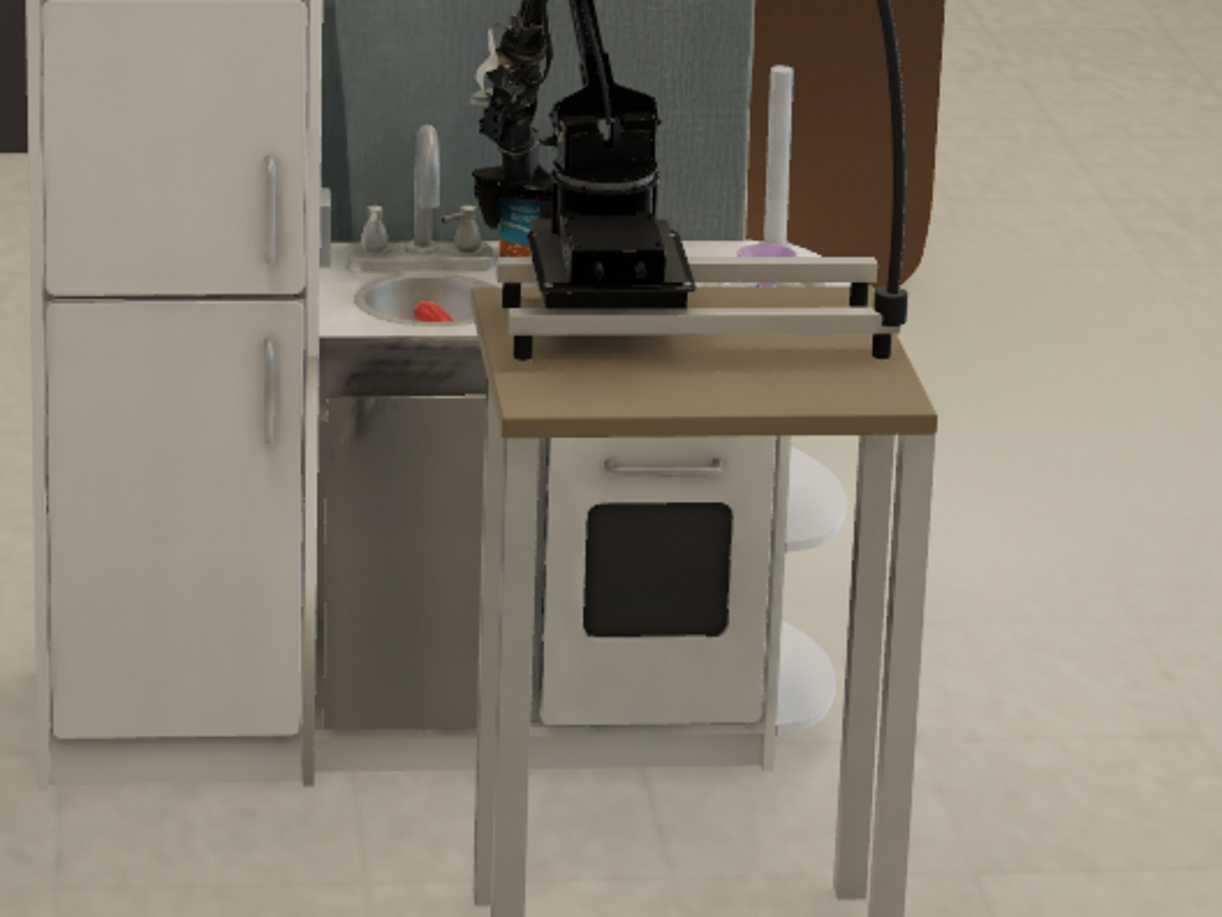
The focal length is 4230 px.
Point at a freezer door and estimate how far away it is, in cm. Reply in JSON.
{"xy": [183, 126], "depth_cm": 419.5}
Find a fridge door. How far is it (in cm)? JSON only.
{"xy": [160, 556], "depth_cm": 435.5}
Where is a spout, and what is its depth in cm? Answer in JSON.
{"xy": [422, 170], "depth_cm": 439.8}
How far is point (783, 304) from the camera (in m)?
4.130
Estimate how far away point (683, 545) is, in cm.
441.1
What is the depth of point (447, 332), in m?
4.320
